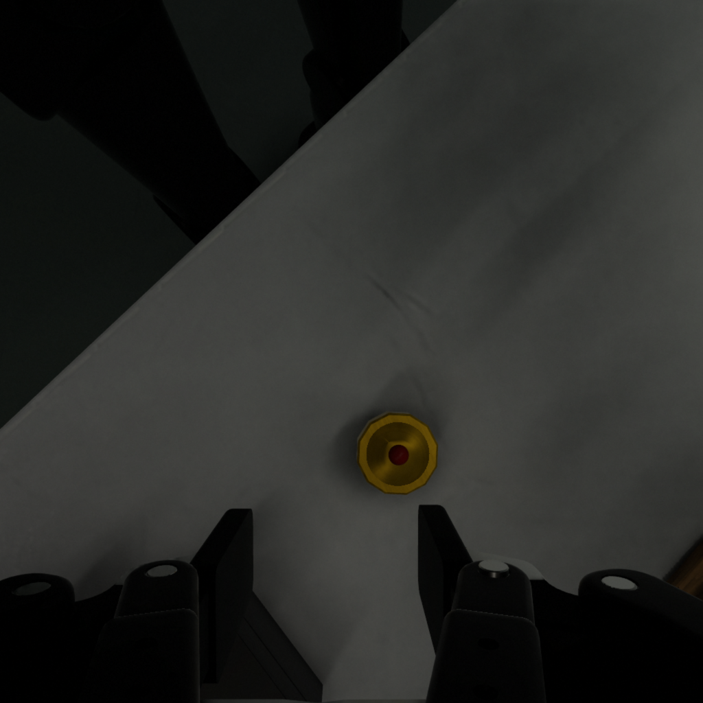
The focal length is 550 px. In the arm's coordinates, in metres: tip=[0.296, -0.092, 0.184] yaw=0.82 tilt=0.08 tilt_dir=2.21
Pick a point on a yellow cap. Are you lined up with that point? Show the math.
Yellow cap: at (384, 456)
Where the gripper would land: (338, 479)
Offset right in the picture ≈ 0.018 m
Offset up in the picture ≈ 0.013 m
Picture right, in the arm's axes = (cos(yaw), sin(yaw)) = (cos(0.82), sin(0.82)) = (0.682, 0.731)
Picture up, in the arm's axes = (-sin(yaw), cos(yaw)) = (-0.731, 0.682)
Move = offset right × picture right + offset up × picture up = 0.018 × (0.682, 0.731) + 0.013 × (-0.731, 0.682) = (0.003, 0.022) m
Target = tip + move = (0.296, -0.092) + (0.003, 0.022) = (0.299, -0.070) m
Length of the move = √(0.003² + 0.022²) = 0.022 m
Lined up (within 0.02 m)? 0.022 ≥ 0.02, so no
